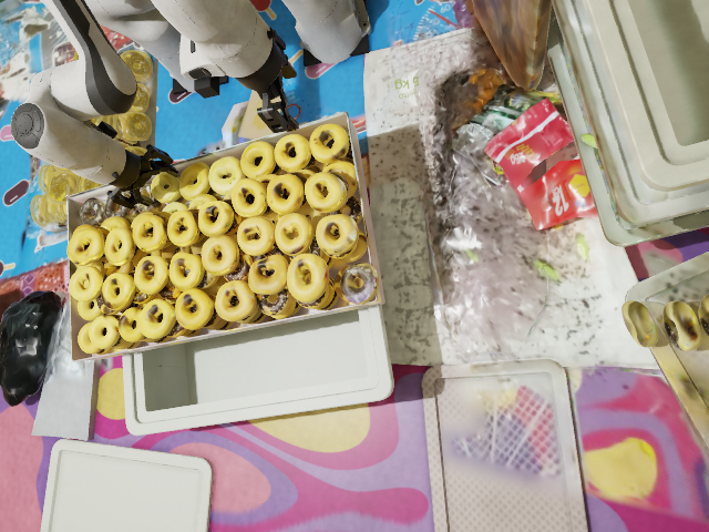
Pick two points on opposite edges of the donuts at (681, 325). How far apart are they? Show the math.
Physical size ≈ 7.6 cm
Edge pixels: (673, 301), (690, 351)
Size in pixels = √((690 − 673)² + (351 − 301)²) = 53 px
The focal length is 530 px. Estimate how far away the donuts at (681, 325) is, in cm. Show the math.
Depth = focal length × physical size / size in pixels = 530 × 7.6 / 53 = 76.0 cm
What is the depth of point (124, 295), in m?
1.076
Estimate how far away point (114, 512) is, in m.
1.303
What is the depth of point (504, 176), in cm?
111.0
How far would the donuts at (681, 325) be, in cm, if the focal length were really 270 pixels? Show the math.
Depth = focal length × physical size / size in pixels = 270 × 7.6 / 53 = 38.7 cm
